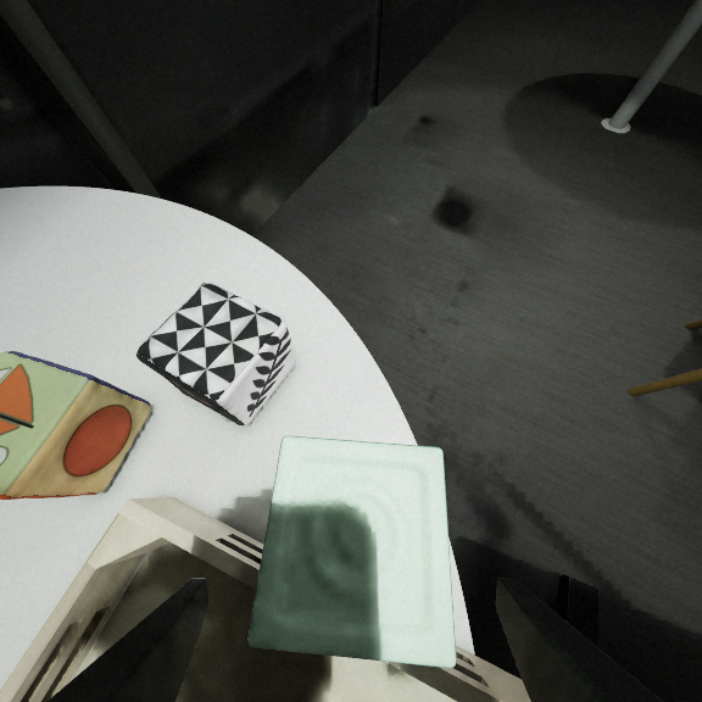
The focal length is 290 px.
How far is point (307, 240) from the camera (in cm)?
132.3
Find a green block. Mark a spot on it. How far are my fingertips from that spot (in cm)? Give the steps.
Where the fingertips would meet: at (352, 593), depth ≈ 8.1 cm
Green block: at (328, 588), depth ≈ 7.9 cm
Ahead = object depth − fingertip depth = 7.9 − 8.1 = -0.2 cm
Right of the fingertips ≈ -0.6 cm
Down from the fingertips ≈ -0.4 cm
Straight-line distance = √(ahead² + right² + down²) = √((-0.2)² + (-0.6)² + (-0.4)²) = 0.7 cm
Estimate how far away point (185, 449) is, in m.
0.248
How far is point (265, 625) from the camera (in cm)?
7.5
